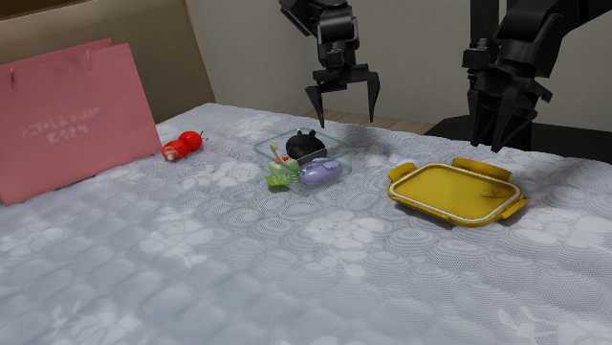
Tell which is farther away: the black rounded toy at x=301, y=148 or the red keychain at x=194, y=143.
The red keychain
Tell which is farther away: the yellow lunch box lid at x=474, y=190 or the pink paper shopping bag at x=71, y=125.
The pink paper shopping bag
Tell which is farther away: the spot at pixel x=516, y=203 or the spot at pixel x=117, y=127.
The spot at pixel x=117, y=127
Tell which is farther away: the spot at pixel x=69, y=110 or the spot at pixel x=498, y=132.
The spot at pixel x=69, y=110
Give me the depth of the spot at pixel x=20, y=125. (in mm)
1037 millimeters
